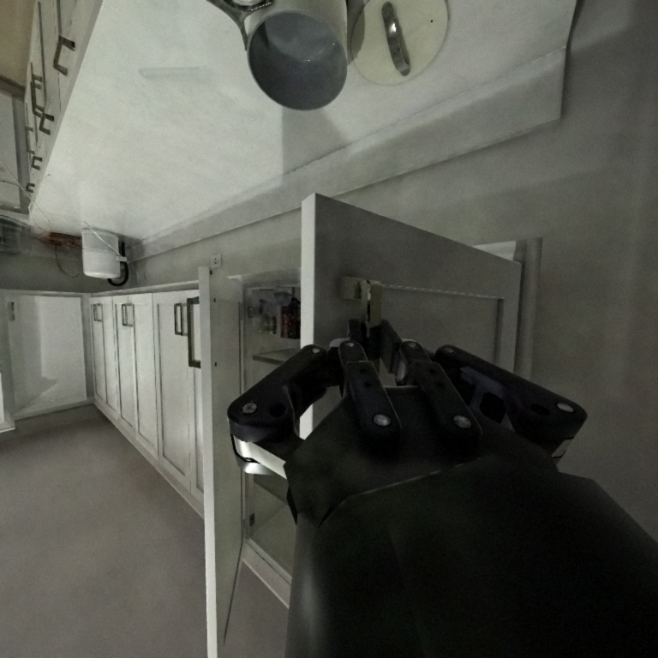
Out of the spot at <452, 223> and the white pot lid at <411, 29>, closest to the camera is the white pot lid at <411, 29>.
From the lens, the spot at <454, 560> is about 3.2 centimetres away.
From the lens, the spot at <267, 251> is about 120.8 centimetres away.
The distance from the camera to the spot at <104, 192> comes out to 127.8 centimetres.
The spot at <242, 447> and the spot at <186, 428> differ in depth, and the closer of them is the spot at <242, 447>.
